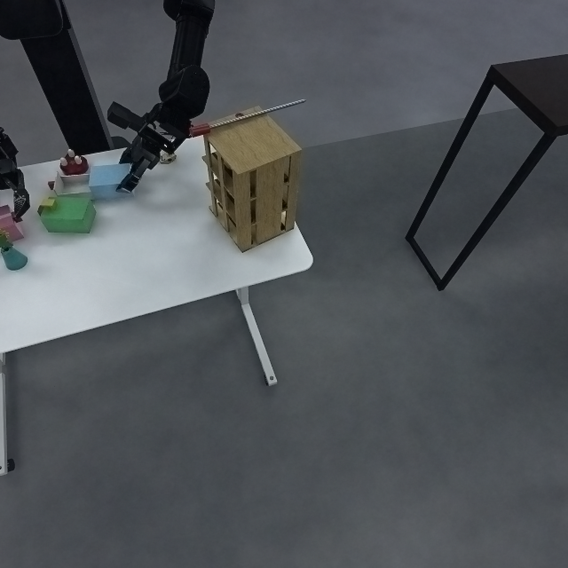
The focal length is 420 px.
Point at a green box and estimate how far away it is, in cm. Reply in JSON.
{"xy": [58, 211], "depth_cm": 104.9}
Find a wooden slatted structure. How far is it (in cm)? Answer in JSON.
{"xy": [242, 160], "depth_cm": 88.1}
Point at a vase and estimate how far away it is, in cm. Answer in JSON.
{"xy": [13, 257], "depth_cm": 98.8}
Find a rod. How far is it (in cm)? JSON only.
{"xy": [206, 128], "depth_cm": 90.7}
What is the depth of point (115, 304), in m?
0.970
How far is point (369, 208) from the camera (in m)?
2.274
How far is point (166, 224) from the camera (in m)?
1.114
